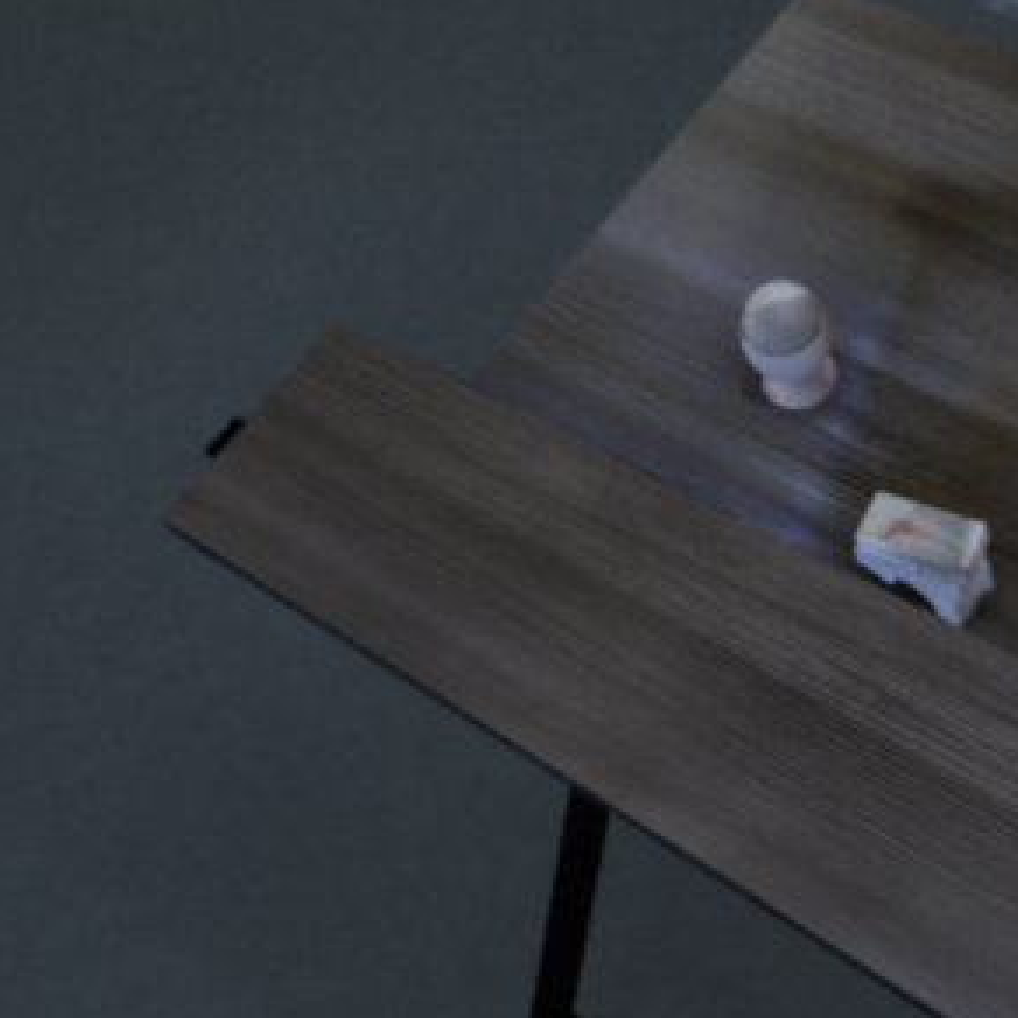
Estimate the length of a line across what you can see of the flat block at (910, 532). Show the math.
Physical size ≈ 6.1 cm
Edge pixels: (864, 517), (979, 556)
Apparent size = √((979 − 864)² + (556 − 517)²) = 121 px
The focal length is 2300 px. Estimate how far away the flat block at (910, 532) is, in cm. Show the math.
Depth = focal length × physical size / apparent size = 2300 × 6.1 / 121 = 116.0 cm
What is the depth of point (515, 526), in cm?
111.4
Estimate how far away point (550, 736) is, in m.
1.041
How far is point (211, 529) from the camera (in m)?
1.153
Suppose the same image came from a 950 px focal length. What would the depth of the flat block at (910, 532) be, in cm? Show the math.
Depth = focal length × physical size / apparent size = 950 × 6.1 / 121 = 47.9 cm
